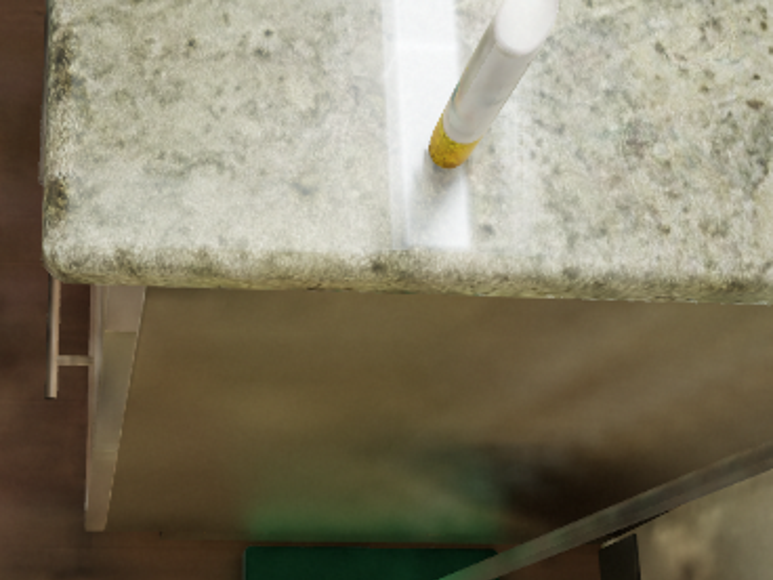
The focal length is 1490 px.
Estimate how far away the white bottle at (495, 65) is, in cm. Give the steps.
Physical span ~ 2.3 cm
Opposite edges: (473, 52), (520, 79)
Span in pixels = sqrt((520 - 473)**2 + (79 - 52)**2) = 54 px
Depth = focal length * physical span / span in pixels = 1490 * 2.3 / 54 = 63.5 cm
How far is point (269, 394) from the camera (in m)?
0.974
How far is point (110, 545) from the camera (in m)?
1.477
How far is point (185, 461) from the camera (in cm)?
115.6
